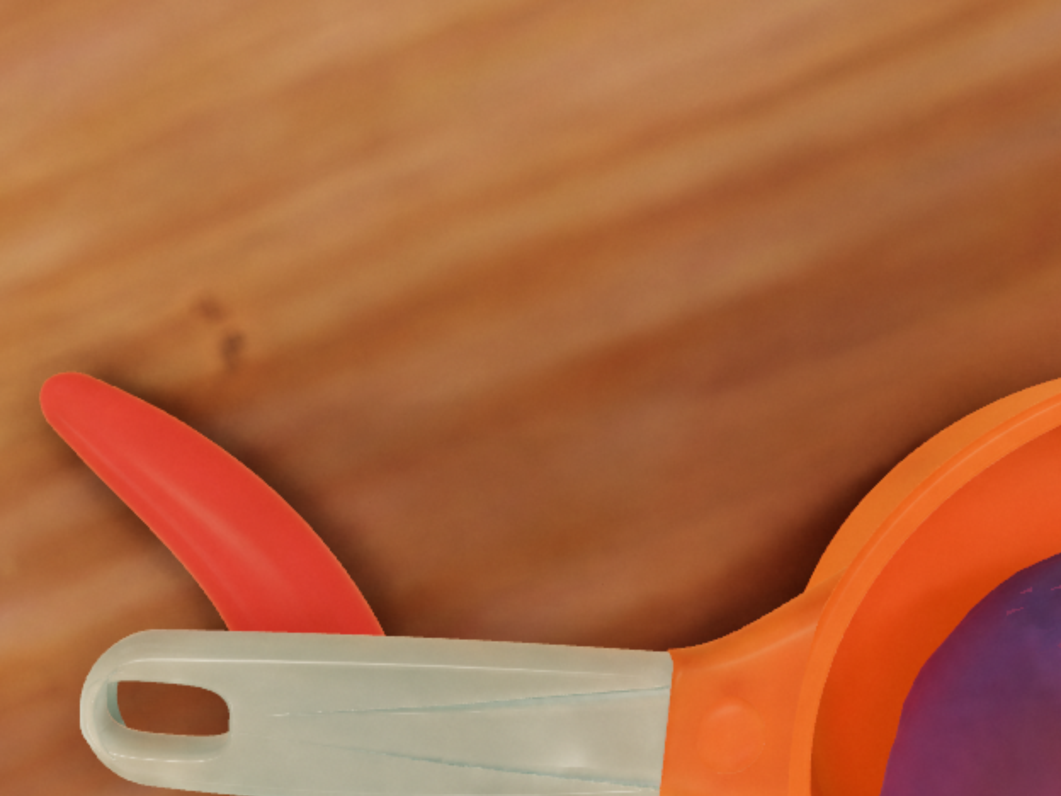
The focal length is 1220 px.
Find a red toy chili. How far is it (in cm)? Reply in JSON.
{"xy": [279, 570], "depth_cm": 14.1}
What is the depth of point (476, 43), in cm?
14.4
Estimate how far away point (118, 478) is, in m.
0.142
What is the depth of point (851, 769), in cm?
15.9
